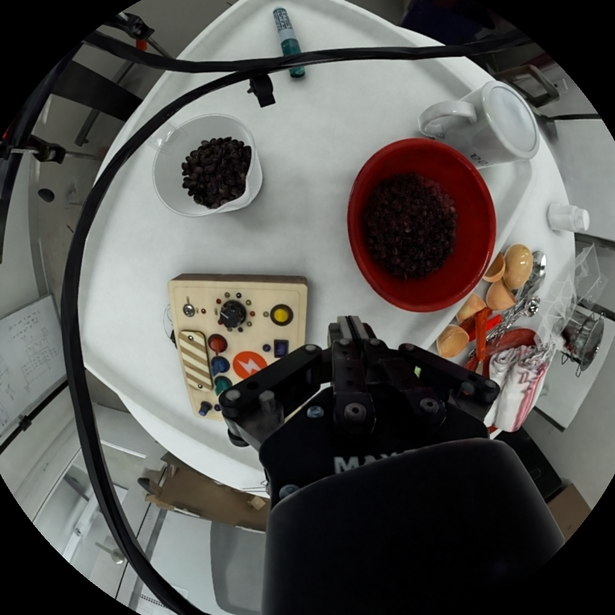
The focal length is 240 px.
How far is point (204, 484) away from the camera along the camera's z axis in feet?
2.109

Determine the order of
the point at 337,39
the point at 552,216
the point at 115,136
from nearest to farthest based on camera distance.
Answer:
the point at 337,39 → the point at 552,216 → the point at 115,136

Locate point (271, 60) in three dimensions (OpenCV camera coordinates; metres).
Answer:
(-0.015, -0.103, 0.062)

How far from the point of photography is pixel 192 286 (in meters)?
0.228

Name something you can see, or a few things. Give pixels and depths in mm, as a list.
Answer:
- red bowl (469, 273): 213 mm
- clear plastic packaging (579, 287): 244 mm
- small white bottle (560, 214): 199 mm
- white striped towel (523, 381): 237 mm
- white printed mug (494, 140): 126 mm
- whole egg (519, 254): 218 mm

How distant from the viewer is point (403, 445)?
0.210 feet

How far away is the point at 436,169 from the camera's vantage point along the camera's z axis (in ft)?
0.636

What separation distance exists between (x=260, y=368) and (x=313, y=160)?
233 mm

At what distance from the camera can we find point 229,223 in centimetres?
23.8

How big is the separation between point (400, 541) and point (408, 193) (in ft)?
0.848

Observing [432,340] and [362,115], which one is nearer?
[362,115]

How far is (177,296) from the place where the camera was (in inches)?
9.12

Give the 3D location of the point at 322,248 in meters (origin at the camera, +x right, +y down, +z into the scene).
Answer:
(0.016, -0.062, 0.249)

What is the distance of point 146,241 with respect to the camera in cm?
23.9

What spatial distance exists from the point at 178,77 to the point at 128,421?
188.4 centimetres

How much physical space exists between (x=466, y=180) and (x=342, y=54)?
189 millimetres

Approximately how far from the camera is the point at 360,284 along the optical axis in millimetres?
263

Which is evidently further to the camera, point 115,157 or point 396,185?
point 396,185
